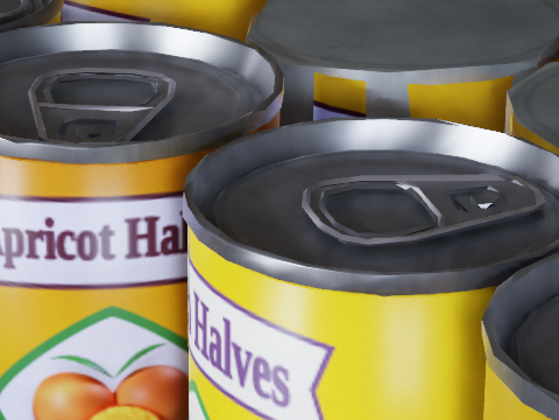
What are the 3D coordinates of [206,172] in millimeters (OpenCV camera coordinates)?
(-10, -5, 308)

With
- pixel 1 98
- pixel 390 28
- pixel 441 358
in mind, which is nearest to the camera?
pixel 441 358

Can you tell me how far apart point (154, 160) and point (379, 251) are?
4.0 cm

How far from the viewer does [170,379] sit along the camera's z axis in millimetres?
330

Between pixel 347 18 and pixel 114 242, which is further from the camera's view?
pixel 347 18

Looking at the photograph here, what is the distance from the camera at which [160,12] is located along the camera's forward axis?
1.292 feet

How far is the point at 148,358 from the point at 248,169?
1.26 inches

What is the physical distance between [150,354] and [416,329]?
6.0 centimetres

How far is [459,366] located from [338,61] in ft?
0.270

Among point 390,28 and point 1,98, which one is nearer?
point 1,98

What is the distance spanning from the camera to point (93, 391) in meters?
0.328

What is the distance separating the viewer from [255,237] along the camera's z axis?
296 mm

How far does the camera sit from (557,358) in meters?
0.265

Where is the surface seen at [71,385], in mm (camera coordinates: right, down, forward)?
(-29, 25, 328)

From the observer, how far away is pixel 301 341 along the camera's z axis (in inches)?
11.13

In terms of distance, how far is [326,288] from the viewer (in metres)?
0.278

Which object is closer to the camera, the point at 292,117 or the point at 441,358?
the point at 441,358

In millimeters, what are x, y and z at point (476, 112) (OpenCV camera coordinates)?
(30, -15, 351)

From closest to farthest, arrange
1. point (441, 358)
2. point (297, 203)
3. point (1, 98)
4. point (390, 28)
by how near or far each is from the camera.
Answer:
point (441, 358), point (297, 203), point (1, 98), point (390, 28)

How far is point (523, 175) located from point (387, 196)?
20 millimetres

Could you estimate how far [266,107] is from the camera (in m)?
0.328

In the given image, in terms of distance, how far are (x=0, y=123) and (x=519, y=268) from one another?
8.8 cm

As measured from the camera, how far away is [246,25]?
1.319ft
